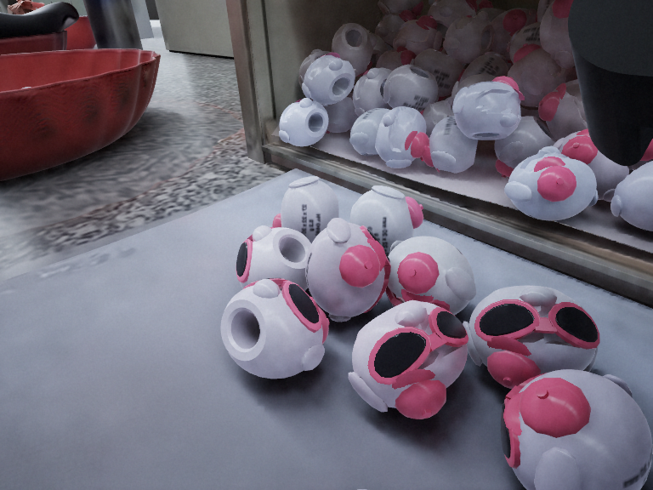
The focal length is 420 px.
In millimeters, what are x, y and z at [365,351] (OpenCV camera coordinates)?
(8, 22, 87)

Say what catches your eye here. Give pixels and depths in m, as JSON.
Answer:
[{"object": "red fluted dish", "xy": [100, 82], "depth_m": 0.234}]

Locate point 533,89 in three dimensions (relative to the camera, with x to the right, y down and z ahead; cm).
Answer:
(8.1, -6.1, 16.5)

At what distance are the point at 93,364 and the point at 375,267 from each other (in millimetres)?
80

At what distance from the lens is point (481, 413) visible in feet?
0.305

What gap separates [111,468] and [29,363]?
47 mm

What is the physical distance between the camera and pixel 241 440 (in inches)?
3.57

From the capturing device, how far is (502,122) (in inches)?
5.92

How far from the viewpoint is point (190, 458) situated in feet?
0.288

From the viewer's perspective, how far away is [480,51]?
0.202 m

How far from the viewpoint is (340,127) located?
0.742 ft

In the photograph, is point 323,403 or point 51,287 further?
point 51,287

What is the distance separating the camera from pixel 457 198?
16.6 cm

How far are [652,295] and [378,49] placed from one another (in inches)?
7.17

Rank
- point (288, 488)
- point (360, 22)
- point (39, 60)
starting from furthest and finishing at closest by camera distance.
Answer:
point (39, 60) → point (360, 22) → point (288, 488)

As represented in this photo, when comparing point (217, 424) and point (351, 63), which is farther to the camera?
point (351, 63)

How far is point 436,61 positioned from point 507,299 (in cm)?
14.7

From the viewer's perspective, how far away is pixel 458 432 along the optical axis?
89mm
